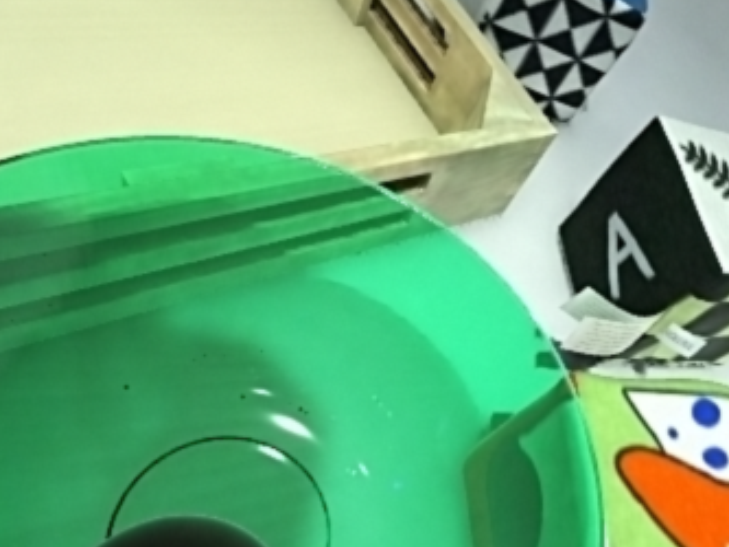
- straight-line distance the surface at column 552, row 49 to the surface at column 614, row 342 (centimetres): 17
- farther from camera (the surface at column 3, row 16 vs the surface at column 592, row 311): surface at column 3, row 16
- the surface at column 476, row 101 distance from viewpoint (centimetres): 28
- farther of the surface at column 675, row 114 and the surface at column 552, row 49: surface at column 675, row 114
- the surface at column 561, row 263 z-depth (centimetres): 29
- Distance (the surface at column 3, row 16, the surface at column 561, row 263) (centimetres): 24
